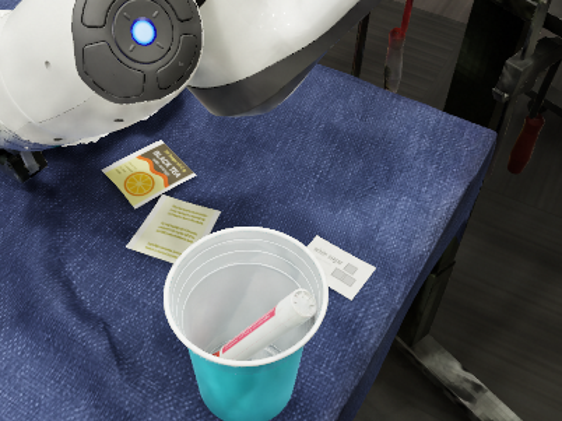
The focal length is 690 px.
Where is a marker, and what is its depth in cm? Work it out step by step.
Position in the image: (283, 320)
Opposite edges: (260, 318), (276, 339)
Size in pixels = sqrt((276 - 260)**2 + (339 - 318)**2) = 26 px
Actual size ~ 1.7 cm
Depth = focal length * actual size / size in pixels = 690 * 1.7 / 26 = 45.1 cm
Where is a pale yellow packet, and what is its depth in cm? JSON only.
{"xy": [175, 234], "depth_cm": 57.5}
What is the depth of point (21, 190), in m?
0.608
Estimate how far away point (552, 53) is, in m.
0.672
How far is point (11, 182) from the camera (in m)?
0.614
